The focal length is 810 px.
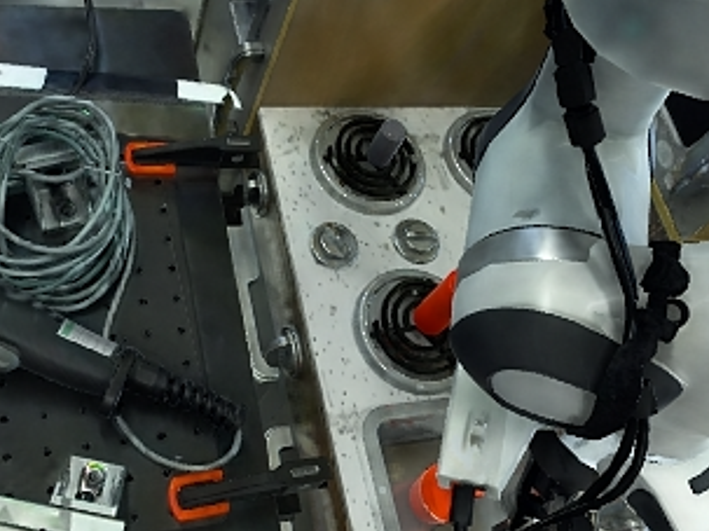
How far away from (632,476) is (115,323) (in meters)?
0.349

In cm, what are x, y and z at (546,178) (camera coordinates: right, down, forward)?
(9.7, -4.4, 42.6)

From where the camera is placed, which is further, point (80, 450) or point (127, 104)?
point (127, 104)

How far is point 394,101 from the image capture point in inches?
37.37

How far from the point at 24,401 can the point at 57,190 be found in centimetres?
16.2

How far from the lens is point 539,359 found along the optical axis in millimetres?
388

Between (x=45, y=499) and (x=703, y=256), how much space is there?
401 mm

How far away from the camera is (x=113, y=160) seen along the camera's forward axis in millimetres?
564

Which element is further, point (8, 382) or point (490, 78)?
point (490, 78)

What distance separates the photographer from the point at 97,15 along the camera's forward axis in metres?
0.694

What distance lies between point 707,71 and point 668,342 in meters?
0.172

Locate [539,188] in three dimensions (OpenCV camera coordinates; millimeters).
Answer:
(93, -39, 423)

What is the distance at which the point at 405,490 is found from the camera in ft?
2.687

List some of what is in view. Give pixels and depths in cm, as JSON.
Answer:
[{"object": "coiled grey cable", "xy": [38, 125], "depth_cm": 54.7}]

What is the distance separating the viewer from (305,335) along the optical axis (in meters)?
0.796

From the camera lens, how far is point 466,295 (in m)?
0.415

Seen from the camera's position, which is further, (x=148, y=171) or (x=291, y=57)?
(x=291, y=57)

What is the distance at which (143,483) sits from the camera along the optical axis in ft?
1.714
